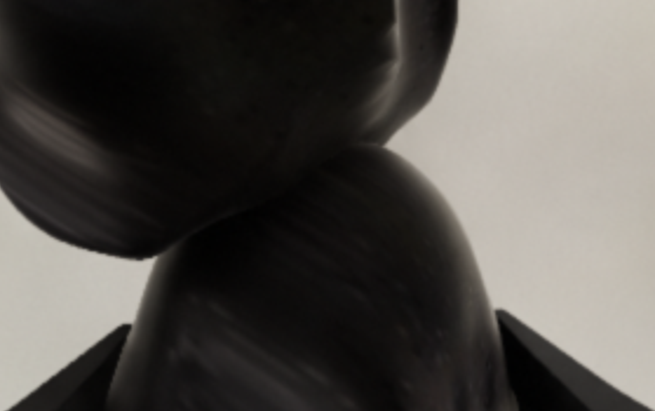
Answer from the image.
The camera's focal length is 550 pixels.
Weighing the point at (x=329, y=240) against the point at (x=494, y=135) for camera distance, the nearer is the point at (x=329, y=240).
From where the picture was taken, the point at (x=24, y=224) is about 20.3 cm away.
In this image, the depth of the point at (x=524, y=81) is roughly 19.4 cm.
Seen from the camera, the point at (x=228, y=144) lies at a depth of 6.7 cm.
